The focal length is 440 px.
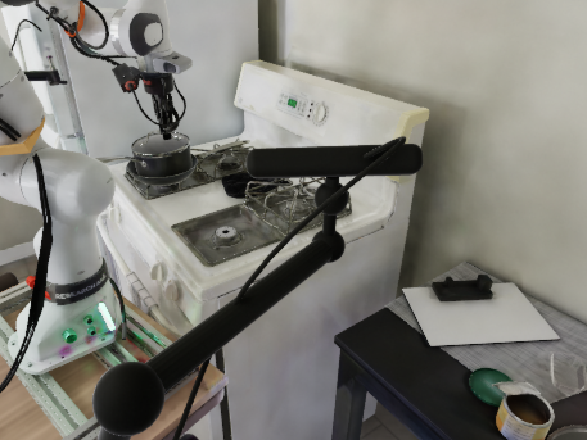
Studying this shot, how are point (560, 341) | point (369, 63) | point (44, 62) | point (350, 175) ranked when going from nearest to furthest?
point (350, 175)
point (560, 341)
point (44, 62)
point (369, 63)

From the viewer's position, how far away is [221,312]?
38.1 centimetres

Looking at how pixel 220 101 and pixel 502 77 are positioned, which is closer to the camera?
pixel 502 77

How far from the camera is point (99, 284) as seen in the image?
84.1 centimetres

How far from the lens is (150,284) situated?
1.207m

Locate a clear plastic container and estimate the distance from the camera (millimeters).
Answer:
(574, 370), 983 millimeters

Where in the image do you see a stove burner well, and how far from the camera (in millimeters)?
(206,225), 1188 millimeters

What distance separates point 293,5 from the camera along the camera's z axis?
1610mm

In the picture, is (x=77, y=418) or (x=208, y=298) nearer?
(x=77, y=418)

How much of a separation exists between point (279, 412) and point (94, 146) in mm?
1021

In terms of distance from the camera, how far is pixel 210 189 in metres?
1.334

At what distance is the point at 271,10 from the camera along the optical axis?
172.1 centimetres

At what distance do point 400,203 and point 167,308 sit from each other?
669 mm

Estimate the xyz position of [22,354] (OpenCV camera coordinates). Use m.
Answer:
(-0.483, 0.240, 0.754)

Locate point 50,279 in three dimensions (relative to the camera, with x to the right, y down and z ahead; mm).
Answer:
(-455, 110, 797)

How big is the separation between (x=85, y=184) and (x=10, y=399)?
46.5cm

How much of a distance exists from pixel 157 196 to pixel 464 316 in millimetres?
885

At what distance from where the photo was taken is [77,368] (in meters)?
0.872

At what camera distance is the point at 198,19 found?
4.778 ft

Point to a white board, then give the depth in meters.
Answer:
[508,311], 1.129 meters
